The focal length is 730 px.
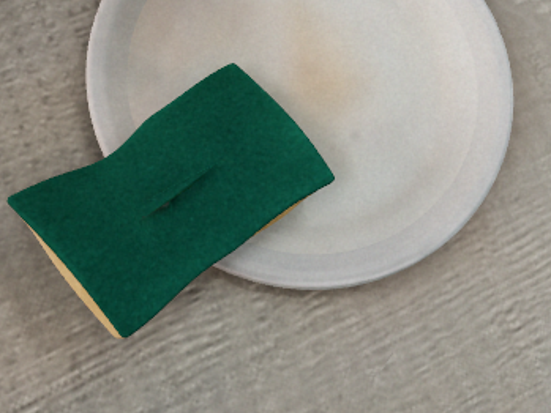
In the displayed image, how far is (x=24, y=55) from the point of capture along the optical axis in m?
0.306

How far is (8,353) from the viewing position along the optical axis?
28.5 centimetres

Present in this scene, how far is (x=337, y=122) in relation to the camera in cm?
31.2

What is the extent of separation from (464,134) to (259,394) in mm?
139

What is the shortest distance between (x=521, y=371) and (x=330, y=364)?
3.27 inches

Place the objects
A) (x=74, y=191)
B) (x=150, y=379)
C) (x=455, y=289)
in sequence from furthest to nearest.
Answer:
(x=455, y=289) → (x=150, y=379) → (x=74, y=191)

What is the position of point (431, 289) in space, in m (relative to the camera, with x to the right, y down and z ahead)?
(0.067, 0.035, 0.306)

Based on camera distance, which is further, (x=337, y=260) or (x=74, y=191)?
(x=337, y=260)

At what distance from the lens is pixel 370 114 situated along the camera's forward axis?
0.314 m

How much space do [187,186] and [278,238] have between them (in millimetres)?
52

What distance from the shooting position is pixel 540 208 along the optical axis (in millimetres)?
317

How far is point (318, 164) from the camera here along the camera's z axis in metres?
0.276

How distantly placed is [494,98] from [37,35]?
0.631 feet

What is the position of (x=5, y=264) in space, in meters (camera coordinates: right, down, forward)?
(-0.102, 0.022, 0.291)

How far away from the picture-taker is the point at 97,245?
0.809 feet

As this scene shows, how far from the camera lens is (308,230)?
0.302 meters

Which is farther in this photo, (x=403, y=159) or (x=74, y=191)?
(x=403, y=159)
